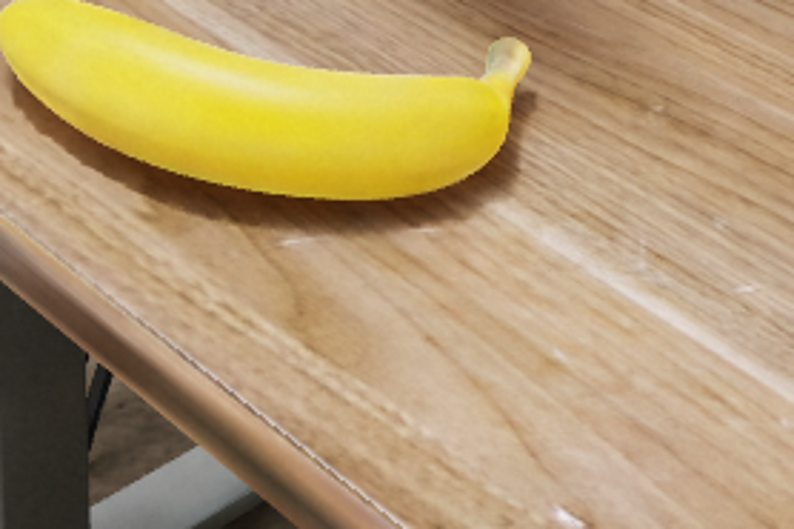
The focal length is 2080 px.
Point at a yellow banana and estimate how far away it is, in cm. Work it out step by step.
Position in the image: (241, 130)
Endpoints: (23, 83), (507, 126)
Size in pixels = sqrt((507 - 23)**2 + (126 - 83)**2) = 486 px
Real size ~ 14.0 cm
Distance from the camera = focal length * real size / size in pixels = 2080 * 14.0 / 486 = 59.9 cm
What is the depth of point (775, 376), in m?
0.528
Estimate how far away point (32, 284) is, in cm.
56.8
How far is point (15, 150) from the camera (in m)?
0.597
